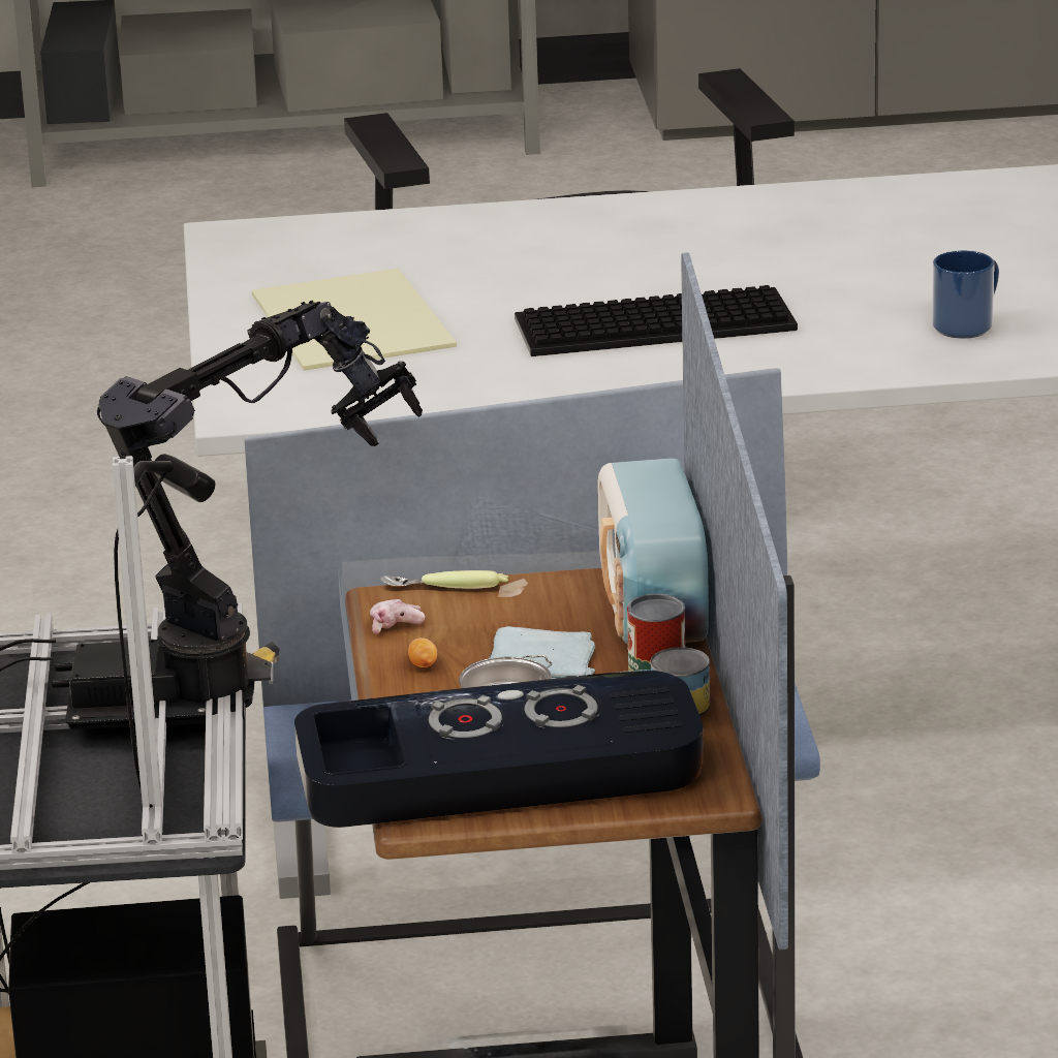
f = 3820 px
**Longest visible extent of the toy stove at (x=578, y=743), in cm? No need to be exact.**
~43 centimeters.

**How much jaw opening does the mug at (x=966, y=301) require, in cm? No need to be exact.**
~8 centimeters.

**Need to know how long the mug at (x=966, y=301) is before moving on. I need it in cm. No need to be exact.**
~12 centimeters.

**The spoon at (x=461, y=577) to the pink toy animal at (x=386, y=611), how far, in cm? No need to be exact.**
~13 centimeters.

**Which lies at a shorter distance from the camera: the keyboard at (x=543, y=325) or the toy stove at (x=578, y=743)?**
The toy stove.

